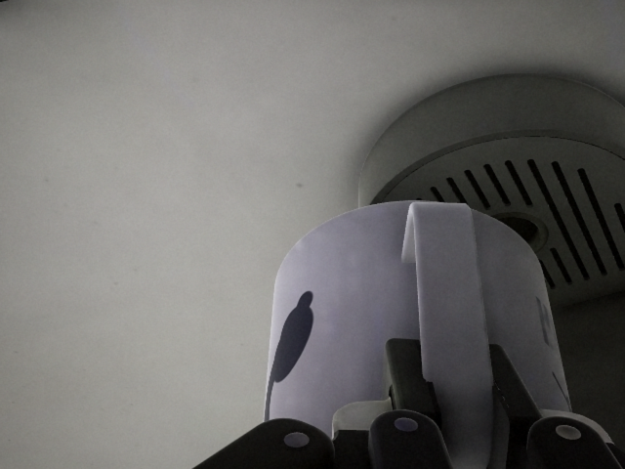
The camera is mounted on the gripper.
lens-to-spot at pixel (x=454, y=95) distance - 245 millimeters
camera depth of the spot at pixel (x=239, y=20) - 236 millimeters
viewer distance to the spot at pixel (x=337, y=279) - 205 millimeters
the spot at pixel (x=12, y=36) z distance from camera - 244 millimeters
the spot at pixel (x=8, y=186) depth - 298 millimeters
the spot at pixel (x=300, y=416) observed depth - 186 millimeters
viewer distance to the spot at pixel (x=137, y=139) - 276 millimeters
